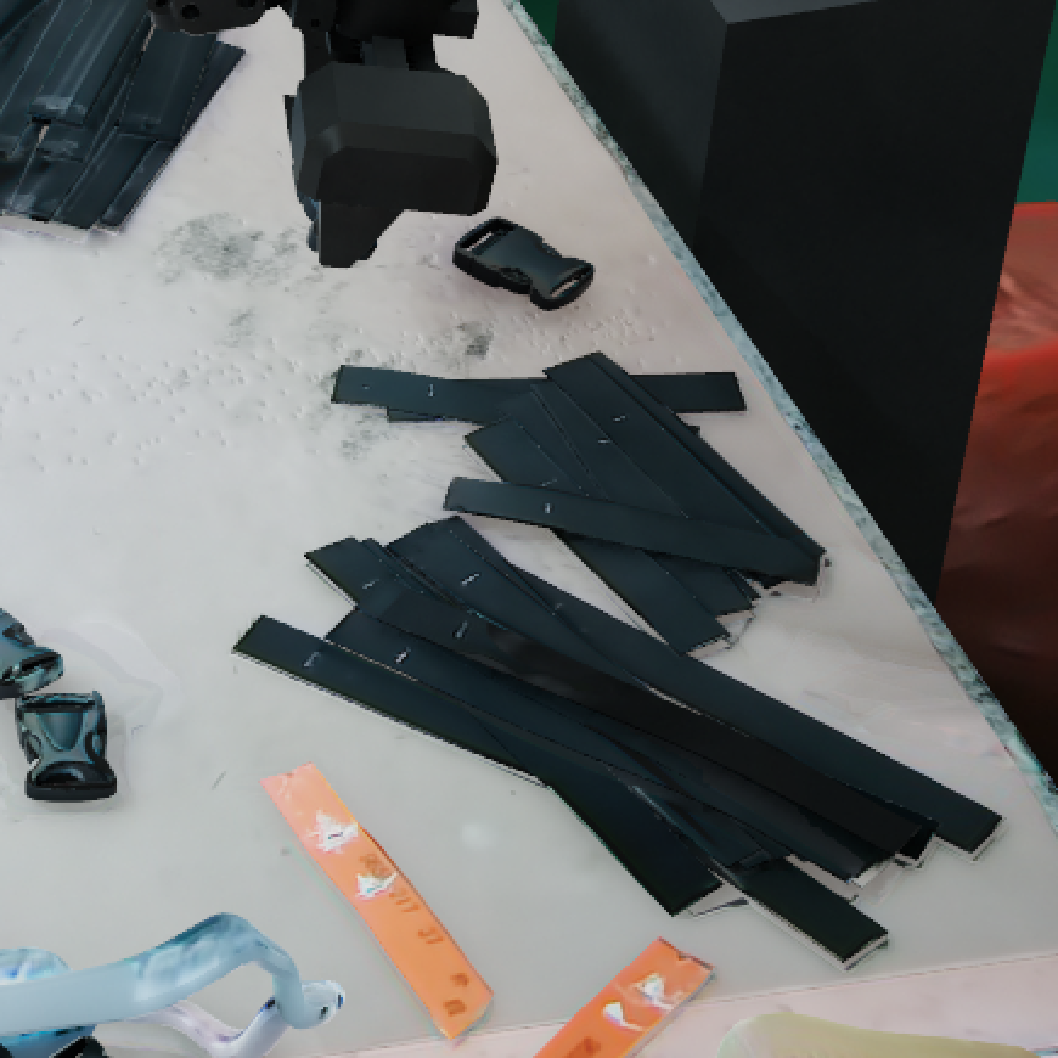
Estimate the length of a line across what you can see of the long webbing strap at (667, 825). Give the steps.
Real span ~ 21.6 cm
Opposite edges: (296, 627), (879, 938)
Span in pixels = sqrt((879 - 296)**2 + (938 - 627)**2) = 661 px
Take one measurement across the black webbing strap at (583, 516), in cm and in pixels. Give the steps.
Real span ~ 12.4 cm
Opposite edges: (447, 488), (821, 566)
Span in pixels = sqrt((821 - 447)**2 + (566 - 488)**2) = 382 px
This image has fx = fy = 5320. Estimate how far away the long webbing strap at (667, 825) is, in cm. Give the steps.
Distance = focal length * real span / span in pixels = 5320 * 21.6 / 661 = 173.8 cm
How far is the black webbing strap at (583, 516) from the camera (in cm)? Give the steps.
Distance = focal length * real span / span in pixels = 5320 * 12.4 / 382 = 172.7 cm
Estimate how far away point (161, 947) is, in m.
1.456
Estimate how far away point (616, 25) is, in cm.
208.8
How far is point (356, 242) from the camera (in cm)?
176.5
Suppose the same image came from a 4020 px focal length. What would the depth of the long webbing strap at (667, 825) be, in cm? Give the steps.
Distance = focal length * real span / span in pixels = 4020 * 21.6 / 661 = 131.4 cm
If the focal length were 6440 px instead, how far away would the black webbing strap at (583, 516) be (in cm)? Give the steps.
Distance = focal length * real span / span in pixels = 6440 * 12.4 / 382 = 209.0 cm
